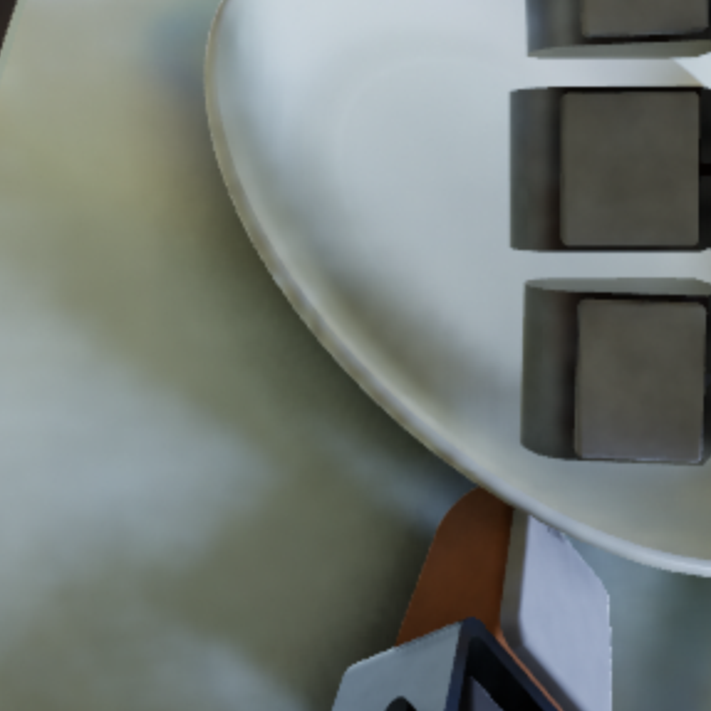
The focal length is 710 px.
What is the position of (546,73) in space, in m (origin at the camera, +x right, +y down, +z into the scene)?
(0.066, -0.098, 0.226)

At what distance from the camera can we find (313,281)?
0.440 feet

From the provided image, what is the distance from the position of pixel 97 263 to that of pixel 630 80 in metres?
0.190

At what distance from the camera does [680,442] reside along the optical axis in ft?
0.384

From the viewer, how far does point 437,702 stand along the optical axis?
89mm

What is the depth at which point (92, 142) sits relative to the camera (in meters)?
0.149

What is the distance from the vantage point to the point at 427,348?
149mm

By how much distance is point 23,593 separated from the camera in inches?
4.37

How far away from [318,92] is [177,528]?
10.7 centimetres

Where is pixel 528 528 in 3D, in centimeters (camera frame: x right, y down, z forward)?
(2.7, 2.5, 11.3)

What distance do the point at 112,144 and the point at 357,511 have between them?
3.53 inches

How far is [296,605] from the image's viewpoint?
0.123 meters

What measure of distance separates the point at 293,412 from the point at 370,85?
0.320 ft

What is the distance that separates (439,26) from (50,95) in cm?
12.0

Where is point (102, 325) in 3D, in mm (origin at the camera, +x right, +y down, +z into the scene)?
(-43, -7, 132)

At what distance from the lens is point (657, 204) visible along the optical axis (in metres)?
0.111

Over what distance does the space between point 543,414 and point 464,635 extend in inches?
1.61

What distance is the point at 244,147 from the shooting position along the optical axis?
136 millimetres
